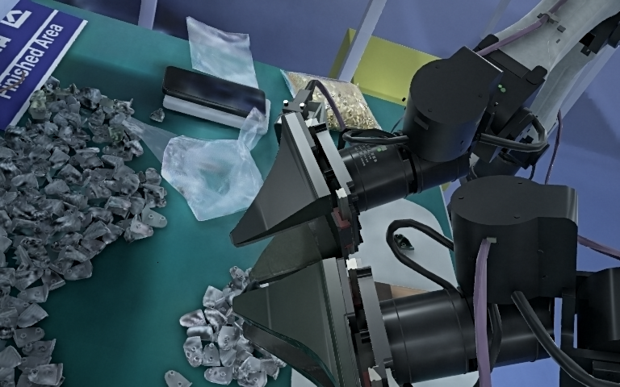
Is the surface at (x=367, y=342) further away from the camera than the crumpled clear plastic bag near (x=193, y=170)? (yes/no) No
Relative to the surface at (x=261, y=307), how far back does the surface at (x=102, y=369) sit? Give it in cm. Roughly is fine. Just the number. 13
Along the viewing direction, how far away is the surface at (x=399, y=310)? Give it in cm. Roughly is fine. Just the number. 37
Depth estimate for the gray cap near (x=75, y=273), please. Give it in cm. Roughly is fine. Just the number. 59
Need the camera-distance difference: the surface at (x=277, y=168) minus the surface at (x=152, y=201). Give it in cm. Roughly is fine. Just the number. -23
